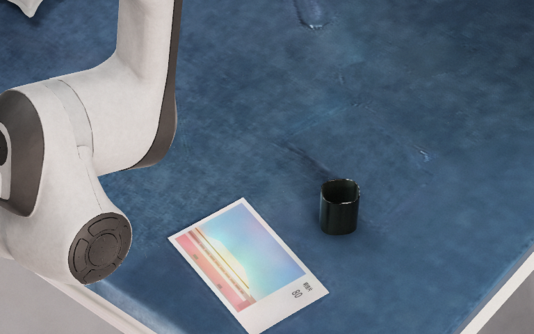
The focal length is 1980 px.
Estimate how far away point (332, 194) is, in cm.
194.0
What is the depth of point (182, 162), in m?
2.002
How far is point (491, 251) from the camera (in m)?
1.934
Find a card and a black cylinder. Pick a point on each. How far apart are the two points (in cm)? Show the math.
Card: pixel (275, 272), depth: about 191.1 cm
Black cylinder: pixel (344, 209), depth: about 191.2 cm
Gap in the image plane: about 9.0 cm
Depth gap = 191.2 - 191.1 = 0.1 cm
Straight-line distance = sqrt(gap in the image plane^2 + depth gap^2) = sqrt(9.0^2 + 0.1^2) = 9.0 cm
